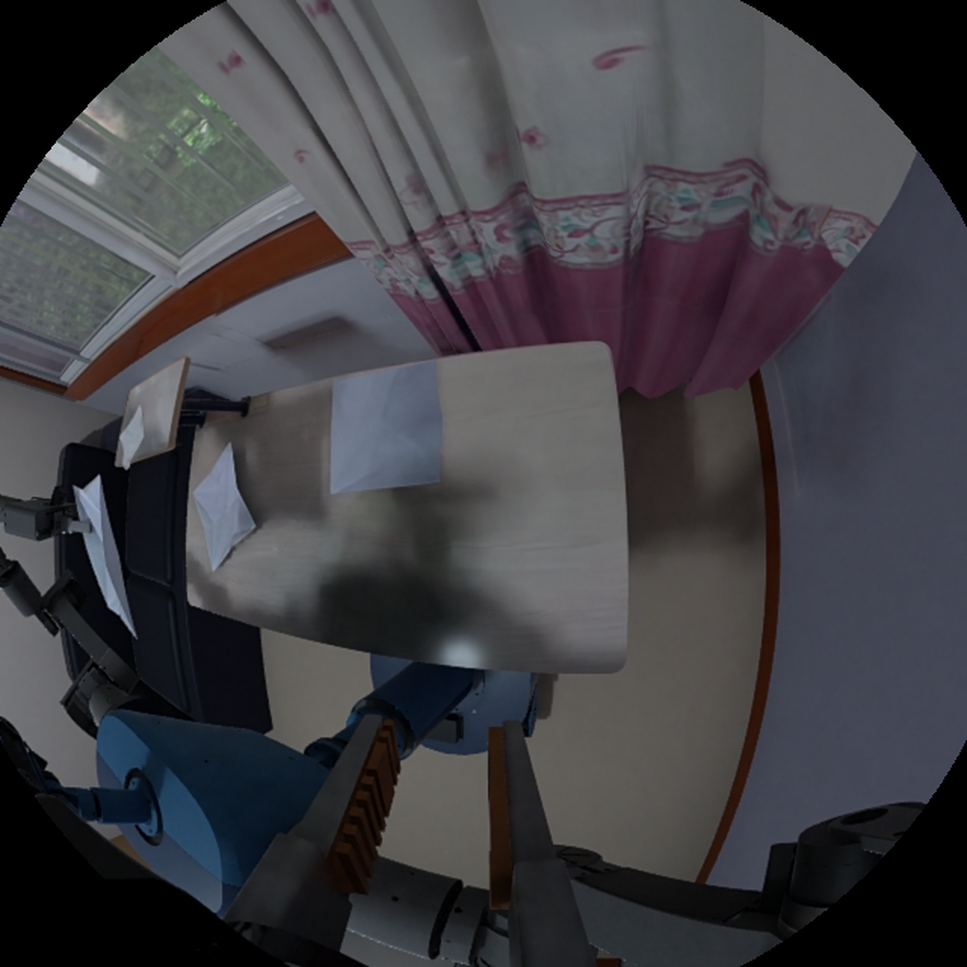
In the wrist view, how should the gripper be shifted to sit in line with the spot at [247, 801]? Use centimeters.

20.8cm left, 24.0cm down

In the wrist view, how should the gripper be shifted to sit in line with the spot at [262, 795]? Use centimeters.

20.6cm left, 25.2cm down

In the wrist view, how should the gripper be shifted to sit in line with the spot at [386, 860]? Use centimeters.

8.1cm left, 29.5cm down

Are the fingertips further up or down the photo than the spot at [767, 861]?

up

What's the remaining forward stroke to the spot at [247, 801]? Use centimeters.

12.8cm

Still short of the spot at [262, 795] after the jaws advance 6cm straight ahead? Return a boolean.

true

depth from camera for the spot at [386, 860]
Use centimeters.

21.4cm

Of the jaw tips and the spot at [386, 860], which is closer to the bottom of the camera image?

the spot at [386, 860]

